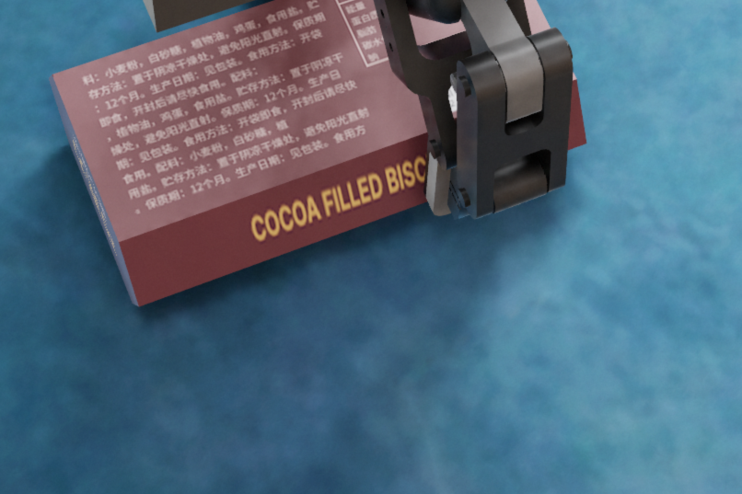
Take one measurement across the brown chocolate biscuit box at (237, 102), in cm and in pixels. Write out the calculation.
Real span ≈ 6.6 cm
Edge pixels: (208, 22), (291, 251)
Span in the image = sqrt((291 - 208)^2 + (251 - 22)^2) = 244 px
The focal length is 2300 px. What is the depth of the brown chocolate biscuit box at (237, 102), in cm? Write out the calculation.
Depth = focal length * real span / span in the image = 2300 * 6.6 / 244 = 62.2 cm
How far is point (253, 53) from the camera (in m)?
0.62
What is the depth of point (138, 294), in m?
0.60
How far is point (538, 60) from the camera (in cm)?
52.6
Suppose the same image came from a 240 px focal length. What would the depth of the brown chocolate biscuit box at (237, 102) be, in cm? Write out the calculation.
Depth = focal length * real span / span in the image = 240 * 6.6 / 244 = 6.5 cm
